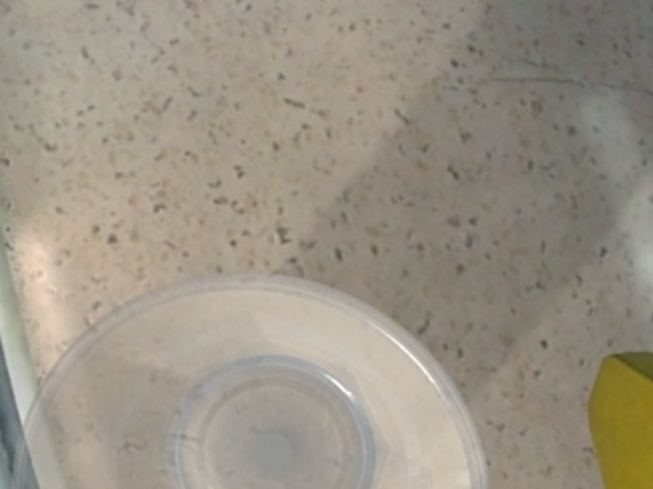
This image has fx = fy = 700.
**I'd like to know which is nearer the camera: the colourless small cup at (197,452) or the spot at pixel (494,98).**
The colourless small cup at (197,452), I think.

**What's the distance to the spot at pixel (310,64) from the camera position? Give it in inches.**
It's 9 in away.

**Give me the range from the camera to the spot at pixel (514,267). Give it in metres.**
Its depth is about 0.21 m.

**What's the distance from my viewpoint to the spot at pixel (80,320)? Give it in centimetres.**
It's roughly 21 cm from the lens.

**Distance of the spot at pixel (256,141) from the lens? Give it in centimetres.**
It's roughly 22 cm from the lens.

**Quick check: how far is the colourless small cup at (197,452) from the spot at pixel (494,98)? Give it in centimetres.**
~14 cm

